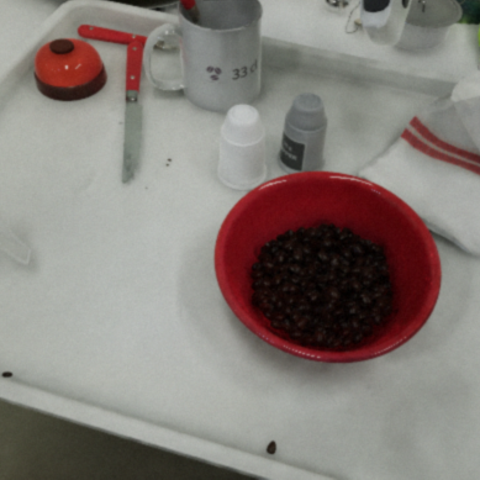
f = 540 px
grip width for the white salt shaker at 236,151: 0.039m
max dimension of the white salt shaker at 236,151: 0.079m
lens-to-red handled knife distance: 0.527m
